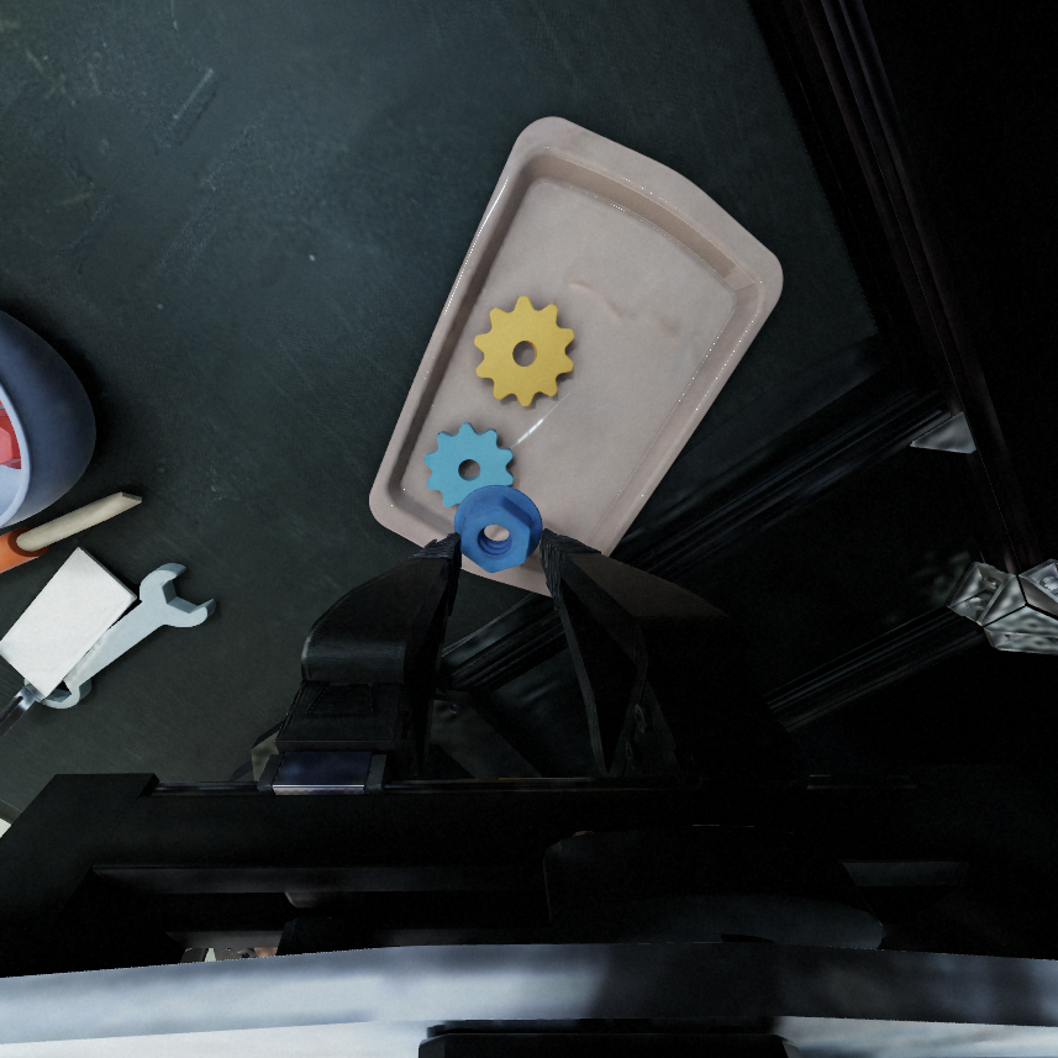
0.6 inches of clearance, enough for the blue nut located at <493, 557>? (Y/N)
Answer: N
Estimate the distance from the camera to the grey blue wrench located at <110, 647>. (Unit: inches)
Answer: 10.1 inches
